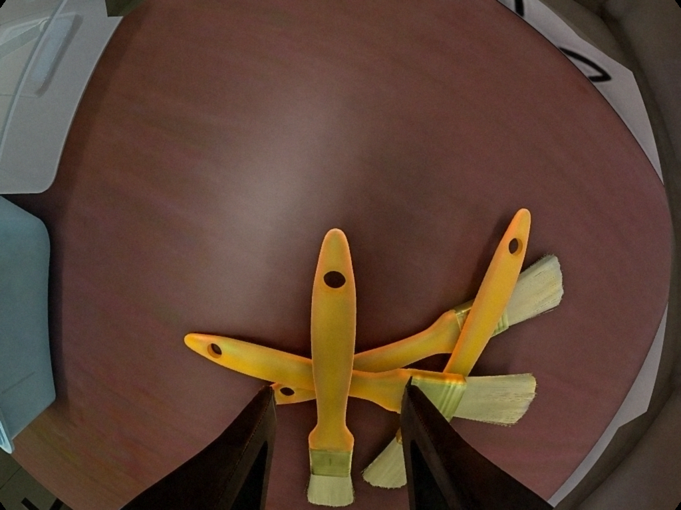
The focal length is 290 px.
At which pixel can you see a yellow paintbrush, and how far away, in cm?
(340,349), 10.0 cm

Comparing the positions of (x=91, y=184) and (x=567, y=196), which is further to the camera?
(x=567, y=196)

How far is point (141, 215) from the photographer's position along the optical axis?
113mm

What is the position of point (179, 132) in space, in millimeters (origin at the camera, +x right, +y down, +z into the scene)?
(-73, -56, 110)

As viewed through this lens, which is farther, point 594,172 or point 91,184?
point 594,172

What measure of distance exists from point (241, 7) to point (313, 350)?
0.17m

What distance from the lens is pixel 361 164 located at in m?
0.12

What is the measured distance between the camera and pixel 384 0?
0.11m

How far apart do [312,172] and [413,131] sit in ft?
0.16

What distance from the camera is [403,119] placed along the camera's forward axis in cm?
11.8

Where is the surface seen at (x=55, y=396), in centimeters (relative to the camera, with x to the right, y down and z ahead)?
(-20.6, 10.2, 11.8)

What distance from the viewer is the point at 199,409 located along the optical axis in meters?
0.13

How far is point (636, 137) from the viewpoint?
0.430 feet

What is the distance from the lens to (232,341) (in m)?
0.12

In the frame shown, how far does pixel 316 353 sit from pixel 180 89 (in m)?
0.13

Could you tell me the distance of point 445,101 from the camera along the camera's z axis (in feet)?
0.39

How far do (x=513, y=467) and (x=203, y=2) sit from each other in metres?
0.37
